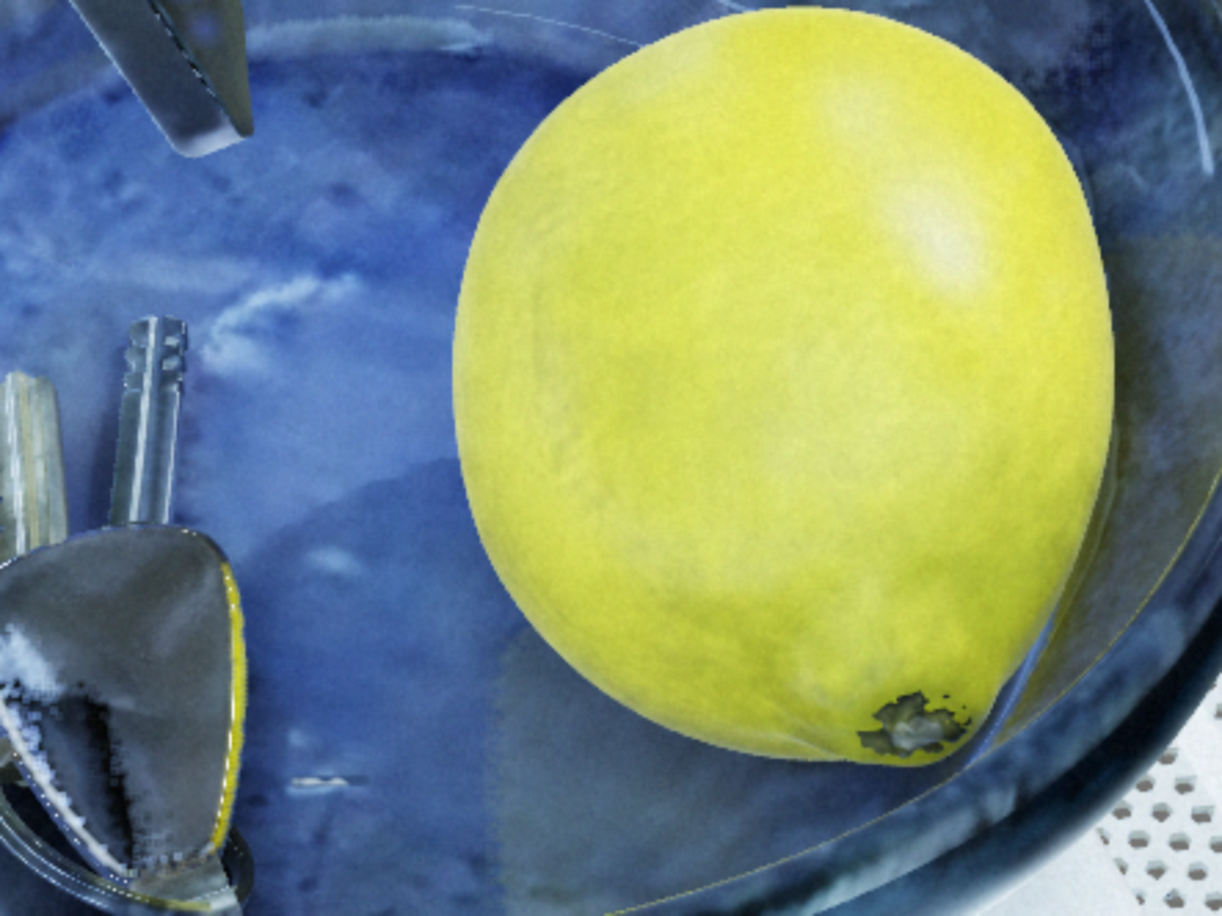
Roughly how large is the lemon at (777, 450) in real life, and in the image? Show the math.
Real size ≈ 7.1 cm
Edge pixels: (756, 755), (809, 8)
Size in pixels = √((809 − 756)² + (755 − 8)²) = 749 px
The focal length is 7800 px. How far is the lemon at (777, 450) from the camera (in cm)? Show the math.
Distance = focal length × real size / size in pixels = 7800 × 7.1 / 749 = 73.9 cm
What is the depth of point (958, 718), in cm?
72.9
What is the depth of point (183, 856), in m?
0.745
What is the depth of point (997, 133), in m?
0.736
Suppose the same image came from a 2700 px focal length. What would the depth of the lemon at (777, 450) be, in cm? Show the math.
Distance = focal length × real size / size in pixels = 2700 × 7.1 / 749 = 25.6 cm
